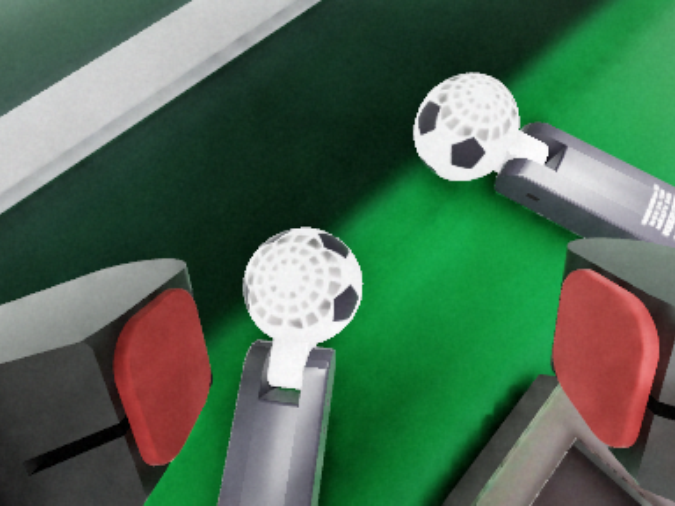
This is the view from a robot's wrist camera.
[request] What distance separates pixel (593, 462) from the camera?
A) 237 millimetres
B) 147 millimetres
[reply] B
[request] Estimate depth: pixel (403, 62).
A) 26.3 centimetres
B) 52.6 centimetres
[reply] A
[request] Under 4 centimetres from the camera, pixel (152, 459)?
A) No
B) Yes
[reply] A
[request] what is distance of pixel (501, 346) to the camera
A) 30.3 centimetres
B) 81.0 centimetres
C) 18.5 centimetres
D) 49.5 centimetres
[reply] C
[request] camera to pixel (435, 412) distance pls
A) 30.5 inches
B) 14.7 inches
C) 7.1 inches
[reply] C
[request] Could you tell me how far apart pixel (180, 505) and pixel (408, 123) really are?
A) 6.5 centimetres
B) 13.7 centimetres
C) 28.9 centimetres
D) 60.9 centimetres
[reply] C
